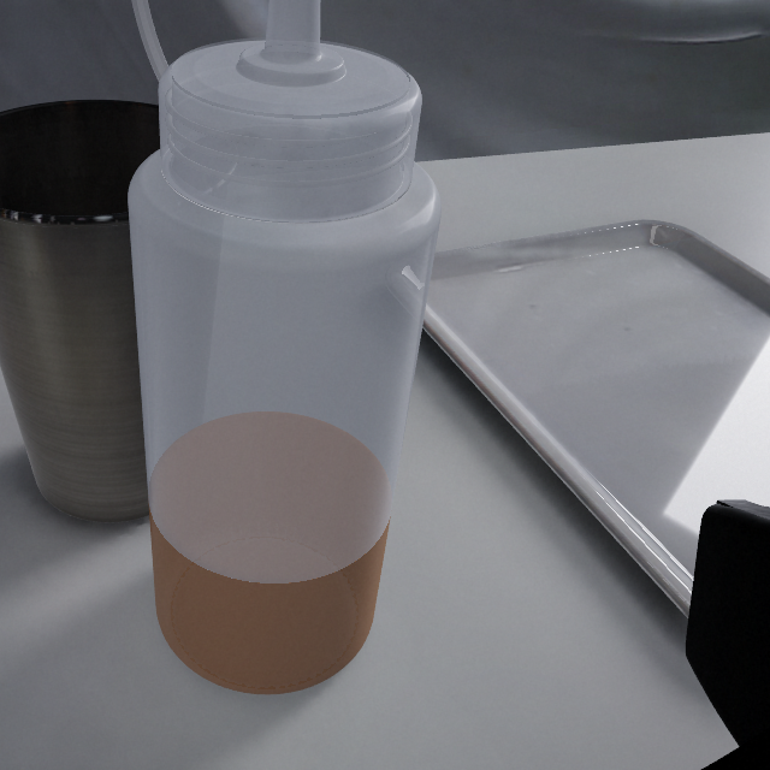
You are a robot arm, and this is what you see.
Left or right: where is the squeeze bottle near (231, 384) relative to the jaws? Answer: Left.
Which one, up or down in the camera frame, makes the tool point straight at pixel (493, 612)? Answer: Down.
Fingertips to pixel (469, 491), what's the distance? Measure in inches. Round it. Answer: 9 inches.
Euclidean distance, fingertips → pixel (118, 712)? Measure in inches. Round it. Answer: 6 inches.
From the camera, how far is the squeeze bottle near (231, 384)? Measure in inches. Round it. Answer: 7 inches.
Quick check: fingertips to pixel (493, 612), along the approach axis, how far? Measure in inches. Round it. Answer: 6 inches.
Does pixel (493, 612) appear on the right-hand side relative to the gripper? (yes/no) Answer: Yes.
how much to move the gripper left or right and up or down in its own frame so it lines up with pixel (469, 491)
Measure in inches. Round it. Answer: Right by 3 inches, down by 3 inches.
